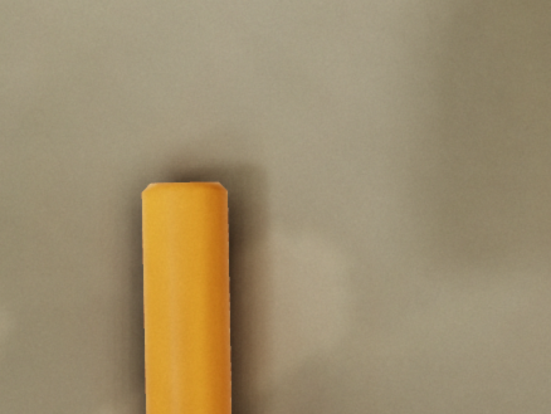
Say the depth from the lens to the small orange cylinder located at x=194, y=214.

~19.6 cm.

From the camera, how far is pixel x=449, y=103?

~21.0 cm.

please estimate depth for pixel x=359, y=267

~21.0 cm.

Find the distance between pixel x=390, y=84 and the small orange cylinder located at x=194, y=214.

~3.8 cm.

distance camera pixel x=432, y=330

~21.0 cm.

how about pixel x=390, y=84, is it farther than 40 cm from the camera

No.

